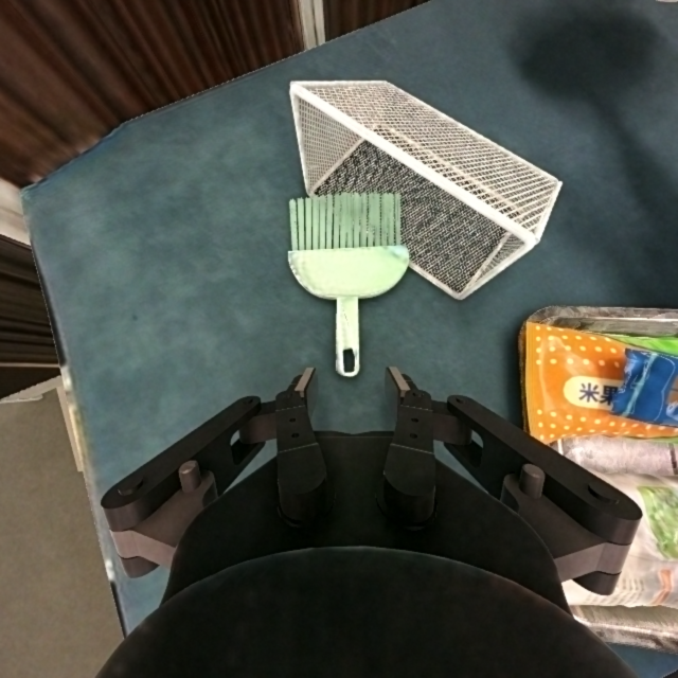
How far above or below the gripper's pointing line is the green dustpan brush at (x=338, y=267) in the wrist camera image?
Estimate: 8 centimetres up.
The green dustpan brush: left or right of the hand?
The green dustpan brush? left.
Quick one: fingertip distance to the surface at (x=129, y=33)?
The fingertips are 44 centimetres from the surface at (x=129, y=33).
What is the fingertip distance to the surface at (x=362, y=271)?
Roughly 12 centimetres.
Across and up/down, how far is the surface at (x=195, y=131) from where the TCP is pointing?
Move 19 centimetres left and 25 centimetres up.
How far does the arm still need to advance before the fingertips are even with the green dustpan brush?
Roughly 9 centimetres.
How much more forward travel do the fingers need to be level with the surface at (x=195, y=131)?
Estimated 17 centimetres.
